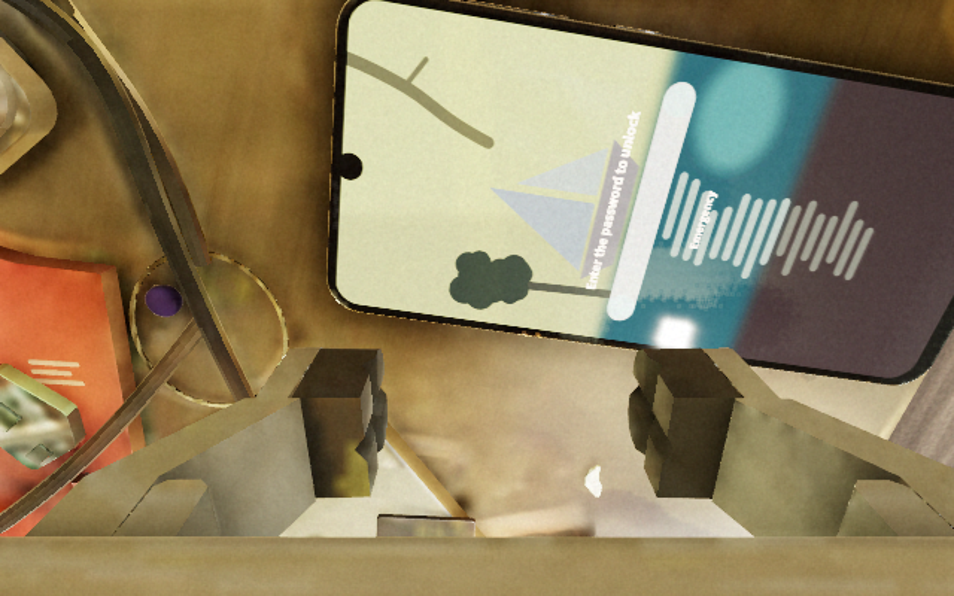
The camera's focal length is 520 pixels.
To point straight at the point at (631, 182), the robot's hand shifts in its camera picture up.
To reach the point at (939, 283), the hand has to go right.
Horizontally, the purple bead is offset from the gripper to the left.
Relative to the gripper, the point at (631, 182) is on the right.
